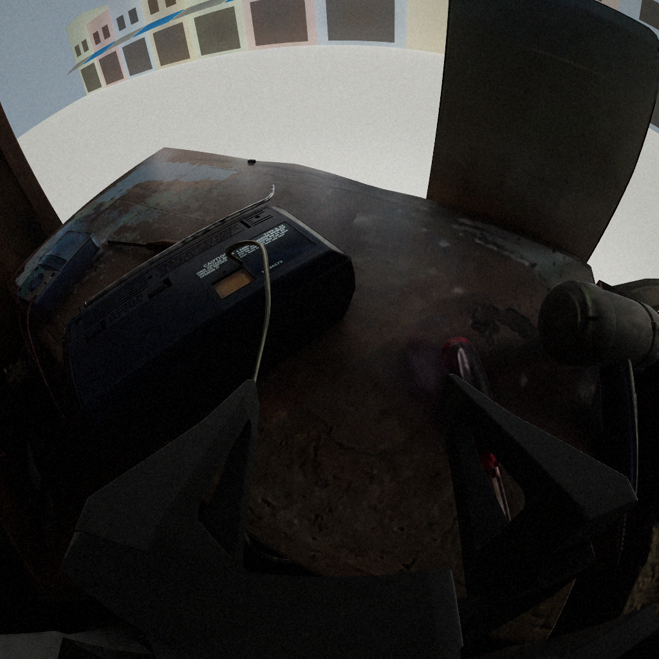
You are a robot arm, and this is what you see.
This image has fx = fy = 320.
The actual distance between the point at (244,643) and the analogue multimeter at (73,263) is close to 50.9 cm.
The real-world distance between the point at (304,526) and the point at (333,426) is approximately 8.3 cm.
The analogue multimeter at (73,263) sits 36.2 cm from the camera.
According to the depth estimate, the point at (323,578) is 3.9 cm from the camera.
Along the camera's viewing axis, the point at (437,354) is 28.5 cm out.
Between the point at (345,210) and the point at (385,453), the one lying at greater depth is the point at (345,210).
